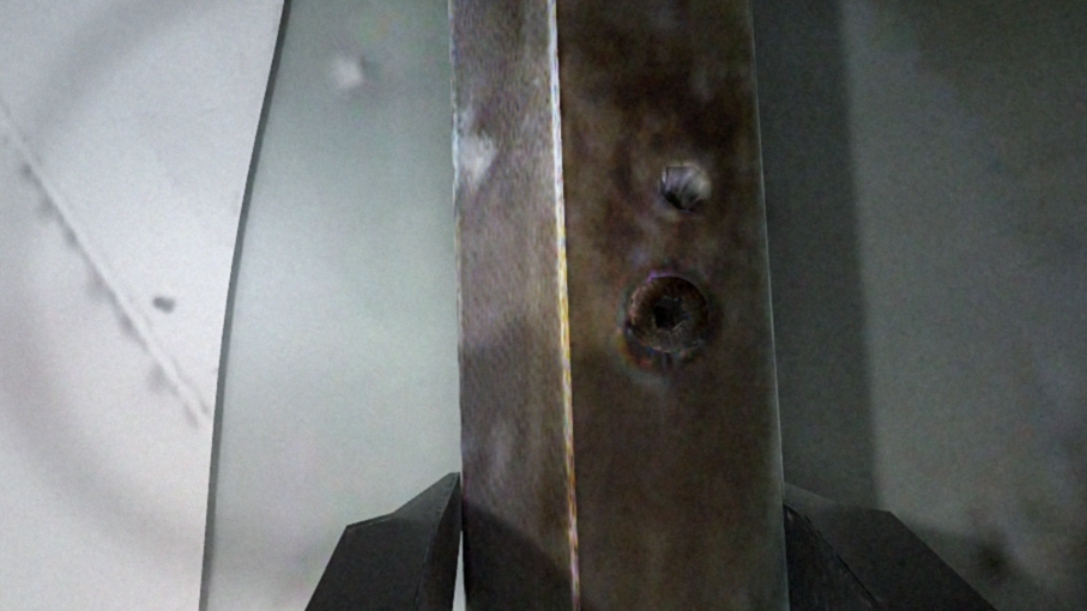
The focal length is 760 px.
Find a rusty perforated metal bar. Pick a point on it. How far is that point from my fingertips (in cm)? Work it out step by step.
Where the fingertips would meet: at (594, 483), depth ≈ 13.4 cm
Rusty perforated metal bar: at (574, 70), depth ≈ 11.0 cm
Forward = object depth − fingertip depth = 11.0 − 13.4 = -2.4 cm
Right of the fingertips ≈ -0.5 cm
Down from the fingertips ≈ -6.4 cm
Total distance = √(forward² + right² + down²) = √((-2.4)² + (-0.5)² + (-6.4)²) = 6.9 cm
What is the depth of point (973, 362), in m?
0.142
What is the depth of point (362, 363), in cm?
15.7
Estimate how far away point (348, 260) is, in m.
0.159
